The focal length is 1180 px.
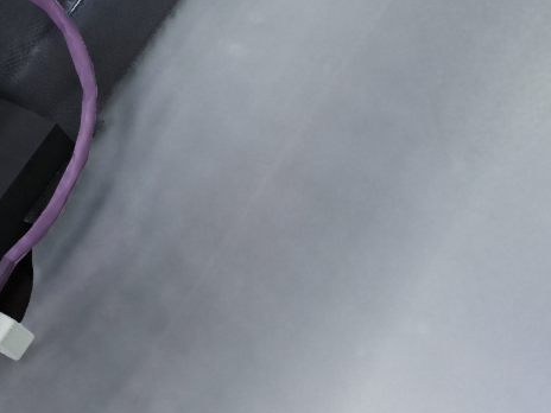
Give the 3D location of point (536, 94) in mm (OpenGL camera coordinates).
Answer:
(120, 52, -536)

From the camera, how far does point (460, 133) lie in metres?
0.538

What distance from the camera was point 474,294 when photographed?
498 mm

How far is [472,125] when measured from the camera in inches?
21.19

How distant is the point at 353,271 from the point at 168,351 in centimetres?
9.0

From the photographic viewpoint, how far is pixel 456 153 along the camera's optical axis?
53.4 centimetres

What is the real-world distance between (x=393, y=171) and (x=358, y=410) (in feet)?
0.375

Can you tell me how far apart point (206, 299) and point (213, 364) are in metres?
0.032

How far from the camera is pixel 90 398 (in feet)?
1.746

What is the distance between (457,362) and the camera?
48.5cm

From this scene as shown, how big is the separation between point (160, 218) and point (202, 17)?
0.118m

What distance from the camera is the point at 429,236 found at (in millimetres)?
518

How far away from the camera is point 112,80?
0.614 meters

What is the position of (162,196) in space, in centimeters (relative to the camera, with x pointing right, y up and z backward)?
(-5.4, 0.5, -57.3)

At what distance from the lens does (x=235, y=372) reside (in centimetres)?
51.6

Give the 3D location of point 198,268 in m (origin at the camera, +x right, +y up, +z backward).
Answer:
(-0.035, -0.029, -0.547)

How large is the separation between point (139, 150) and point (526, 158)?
19.1 centimetres
